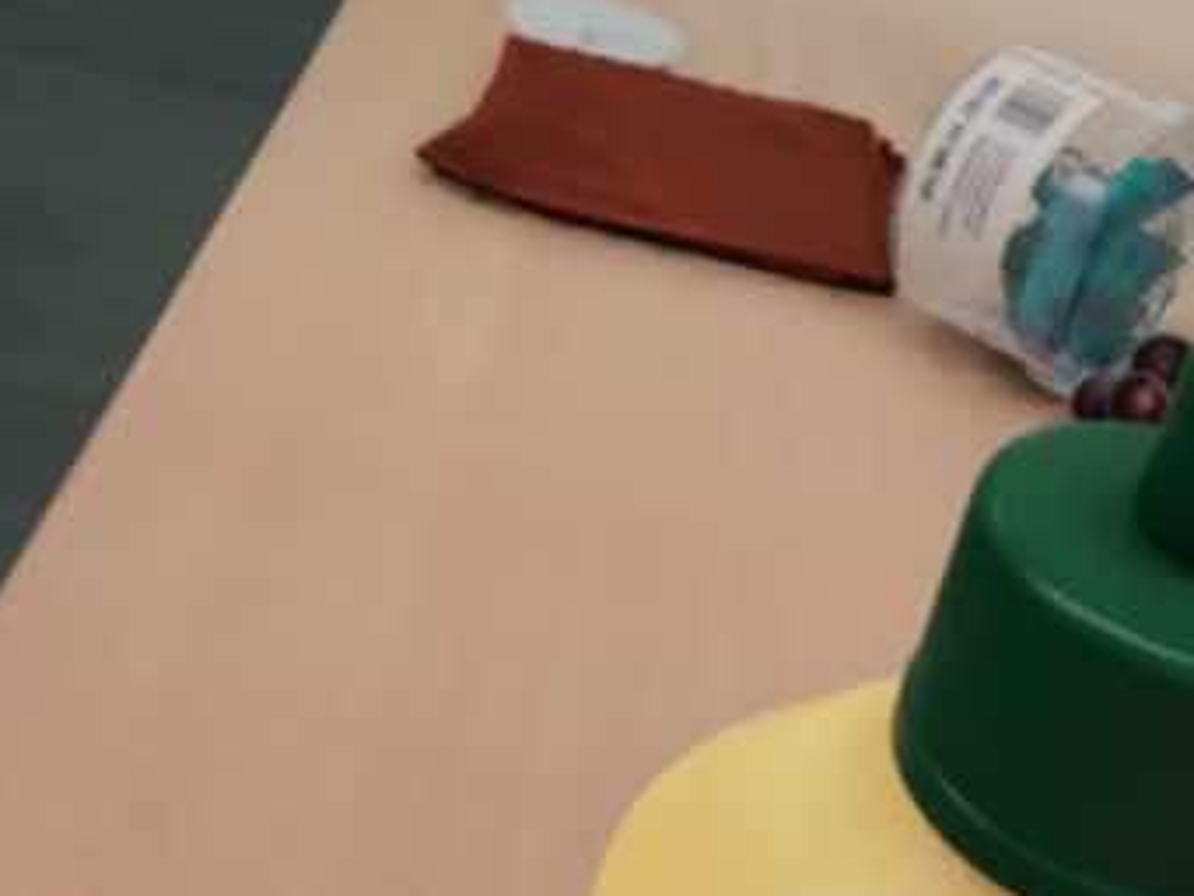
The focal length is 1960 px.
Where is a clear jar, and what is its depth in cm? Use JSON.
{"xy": [1034, 131], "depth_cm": 59.8}
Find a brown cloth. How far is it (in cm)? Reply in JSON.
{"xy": [621, 159], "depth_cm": 68.9}
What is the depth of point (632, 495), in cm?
52.2
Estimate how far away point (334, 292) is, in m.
0.573
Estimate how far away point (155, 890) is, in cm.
36.5
